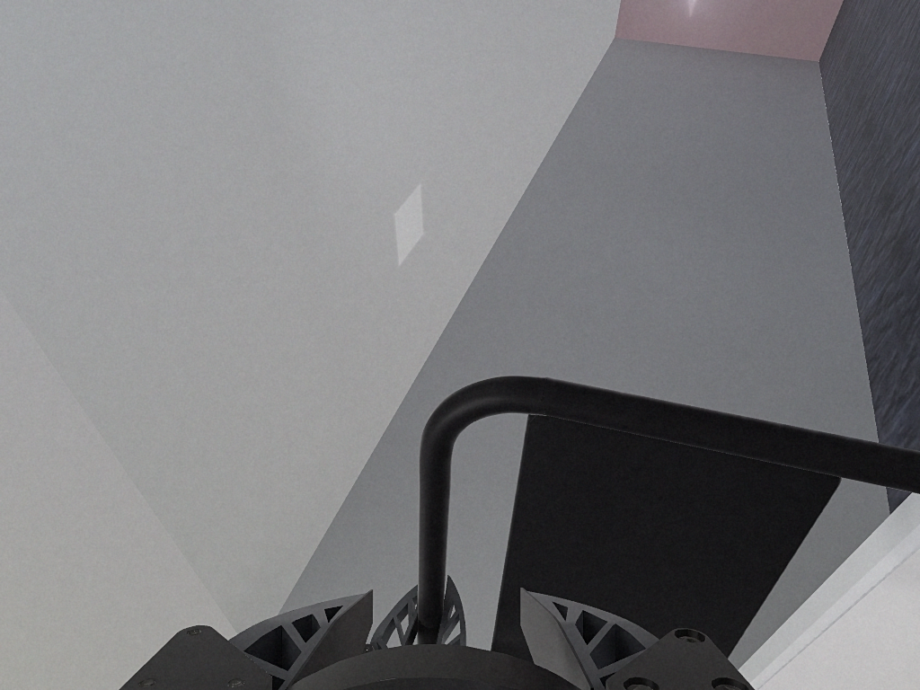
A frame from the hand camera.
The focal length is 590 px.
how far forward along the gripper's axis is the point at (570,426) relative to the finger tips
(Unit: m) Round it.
0.08
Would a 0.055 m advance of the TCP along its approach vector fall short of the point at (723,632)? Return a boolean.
true
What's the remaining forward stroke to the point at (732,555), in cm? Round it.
10
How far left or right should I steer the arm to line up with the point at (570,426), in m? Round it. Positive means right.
+0.05
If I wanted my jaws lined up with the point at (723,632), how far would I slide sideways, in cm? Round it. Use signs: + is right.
+14
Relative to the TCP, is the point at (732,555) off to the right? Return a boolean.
true
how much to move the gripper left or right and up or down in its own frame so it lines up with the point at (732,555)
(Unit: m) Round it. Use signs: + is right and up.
+0.13, -0.02
